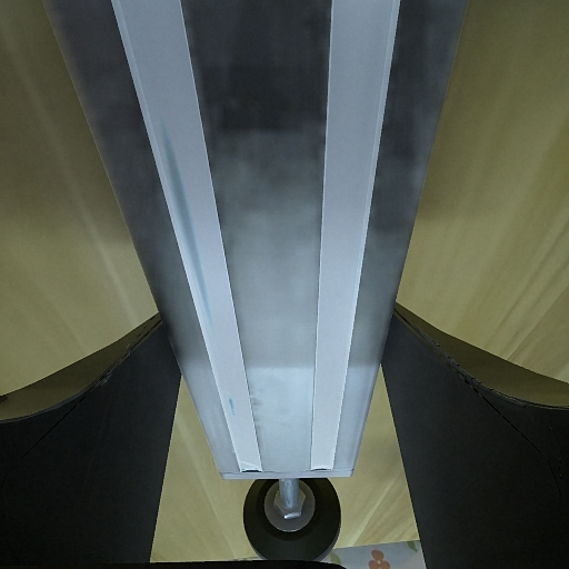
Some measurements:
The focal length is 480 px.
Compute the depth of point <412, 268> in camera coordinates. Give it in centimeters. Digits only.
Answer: 19.4
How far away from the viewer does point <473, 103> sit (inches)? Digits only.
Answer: 5.4
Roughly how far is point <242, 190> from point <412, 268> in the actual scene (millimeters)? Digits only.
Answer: 120
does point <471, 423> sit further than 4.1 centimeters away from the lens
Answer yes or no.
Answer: yes
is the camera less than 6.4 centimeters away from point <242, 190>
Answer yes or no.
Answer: no
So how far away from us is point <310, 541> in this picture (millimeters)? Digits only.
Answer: 262
